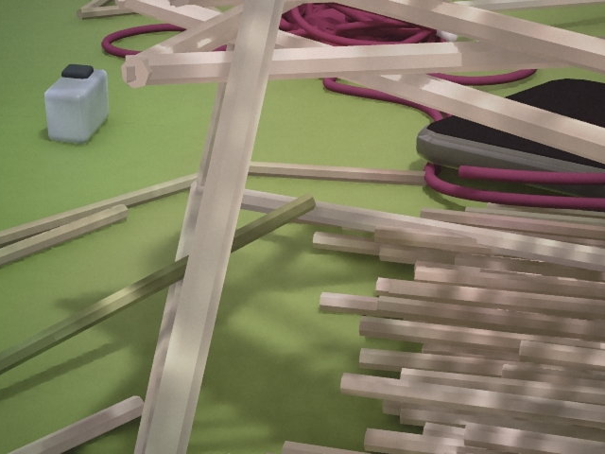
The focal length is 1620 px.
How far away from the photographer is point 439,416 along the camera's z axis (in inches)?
10.27

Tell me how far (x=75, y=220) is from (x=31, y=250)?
1.9 cm

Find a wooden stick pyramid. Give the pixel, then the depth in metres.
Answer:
(208, 223), 0.178 metres

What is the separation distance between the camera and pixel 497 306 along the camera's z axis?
29.7 cm

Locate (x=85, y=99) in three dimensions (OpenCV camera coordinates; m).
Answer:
(-0.056, -0.033, 0.421)

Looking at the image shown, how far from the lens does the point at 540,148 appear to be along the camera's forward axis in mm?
366

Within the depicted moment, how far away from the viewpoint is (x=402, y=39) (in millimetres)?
477

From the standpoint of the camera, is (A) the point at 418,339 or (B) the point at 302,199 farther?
(B) the point at 302,199

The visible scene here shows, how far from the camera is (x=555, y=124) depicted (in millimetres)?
194

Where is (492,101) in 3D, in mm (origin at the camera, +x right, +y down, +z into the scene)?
(24, -16, 202)

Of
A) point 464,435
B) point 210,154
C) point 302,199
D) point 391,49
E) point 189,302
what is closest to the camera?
point 189,302

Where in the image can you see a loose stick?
[117,416]

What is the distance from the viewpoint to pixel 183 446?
17.5cm

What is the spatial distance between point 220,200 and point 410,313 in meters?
0.118

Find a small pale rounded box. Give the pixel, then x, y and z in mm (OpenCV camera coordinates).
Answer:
[76,120], at (-59, -28, 420)

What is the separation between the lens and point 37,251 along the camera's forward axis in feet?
1.144

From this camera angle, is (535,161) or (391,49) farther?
(535,161)

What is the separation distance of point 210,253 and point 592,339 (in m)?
0.123

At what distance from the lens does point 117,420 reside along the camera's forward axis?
26.8 cm

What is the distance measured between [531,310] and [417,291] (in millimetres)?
21
